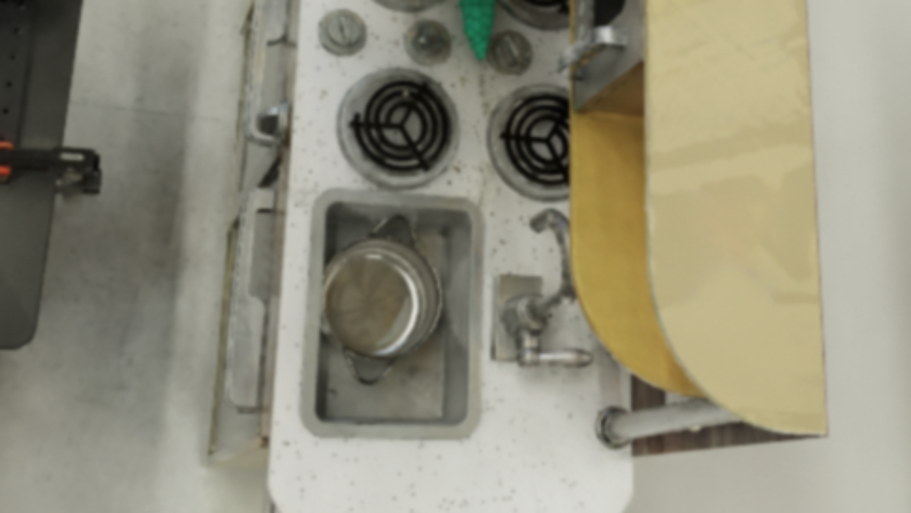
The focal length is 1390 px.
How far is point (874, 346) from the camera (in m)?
2.293
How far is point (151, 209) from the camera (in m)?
1.942
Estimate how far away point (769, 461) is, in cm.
216.6
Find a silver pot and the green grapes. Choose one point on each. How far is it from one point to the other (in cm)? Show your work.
Silver pot: pixel (355, 316), depth ≈ 150.0 cm
Green grapes: pixel (481, 6), depth ≈ 154.8 cm
Difference across the image ≈ 36.1 cm
Depth difference = 154.8 − 150.0 = 4.8 cm
Total distance = √(difference across the image² + depth difference²) = √(36.1² + 4.8²) = 36.4 cm
